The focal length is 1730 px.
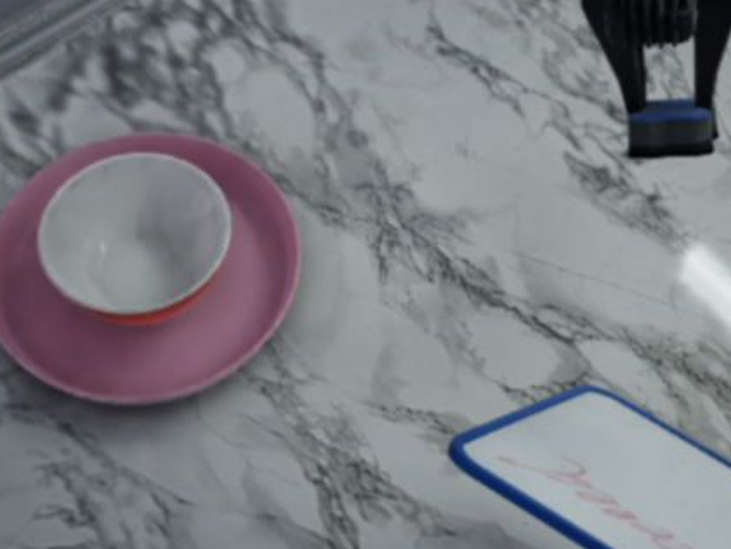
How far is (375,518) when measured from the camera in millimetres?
1011

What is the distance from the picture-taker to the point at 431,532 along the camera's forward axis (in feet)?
3.296

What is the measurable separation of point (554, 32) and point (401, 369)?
0.289 metres

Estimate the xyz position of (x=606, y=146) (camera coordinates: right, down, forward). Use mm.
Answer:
(161, -85, 1150)

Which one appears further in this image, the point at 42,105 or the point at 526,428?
the point at 42,105

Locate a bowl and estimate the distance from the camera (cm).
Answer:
[132,254], 109.9 cm

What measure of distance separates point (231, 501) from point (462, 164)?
28.1 cm

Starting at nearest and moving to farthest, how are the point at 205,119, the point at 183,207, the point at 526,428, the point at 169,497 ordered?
the point at 526,428, the point at 169,497, the point at 183,207, the point at 205,119

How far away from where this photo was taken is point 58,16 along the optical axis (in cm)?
128.1

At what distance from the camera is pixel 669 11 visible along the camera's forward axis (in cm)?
71.2

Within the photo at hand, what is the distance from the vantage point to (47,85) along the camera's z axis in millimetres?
1194

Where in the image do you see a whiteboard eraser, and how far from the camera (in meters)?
(672,134), 0.791 meters

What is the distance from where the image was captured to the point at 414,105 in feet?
3.853

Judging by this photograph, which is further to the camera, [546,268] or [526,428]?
[546,268]

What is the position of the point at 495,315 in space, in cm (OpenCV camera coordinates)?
(8.2, 2.6, 108.2)

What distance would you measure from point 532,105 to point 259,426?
11.79 inches

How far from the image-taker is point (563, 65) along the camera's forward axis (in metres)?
1.189

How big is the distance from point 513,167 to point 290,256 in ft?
0.548

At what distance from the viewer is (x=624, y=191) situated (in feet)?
3.707
